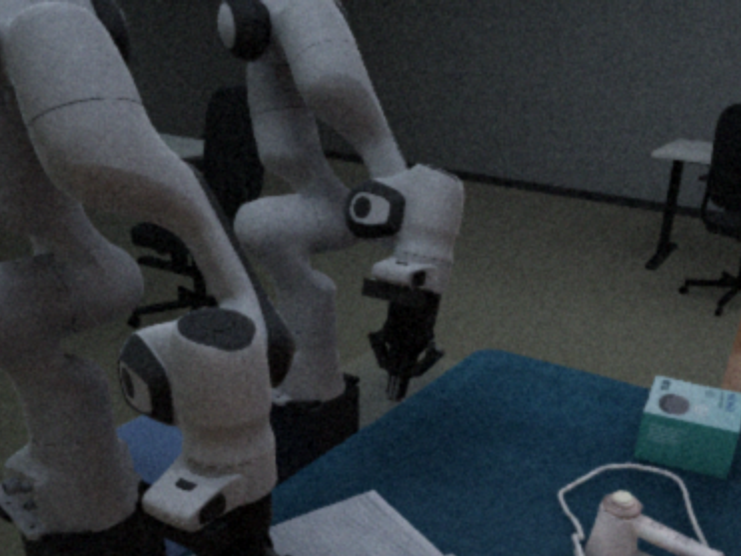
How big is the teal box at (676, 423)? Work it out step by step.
Real span: about 16.3 cm
Edge pixels: (641, 416), (738, 437)
Span in pixels = sqrt((738 - 641)^2 + (437 - 416)^2) = 99 px
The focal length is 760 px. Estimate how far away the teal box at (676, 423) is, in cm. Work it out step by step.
Distance = focal length * real span / span in pixels = 760 * 16.3 / 99 = 125.1 cm
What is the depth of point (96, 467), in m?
1.07
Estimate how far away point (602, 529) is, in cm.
106.3
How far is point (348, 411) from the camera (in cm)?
155.1
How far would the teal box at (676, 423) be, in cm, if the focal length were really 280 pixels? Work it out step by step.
Distance = focal length * real span / span in pixels = 280 * 16.3 / 99 = 46.1 cm
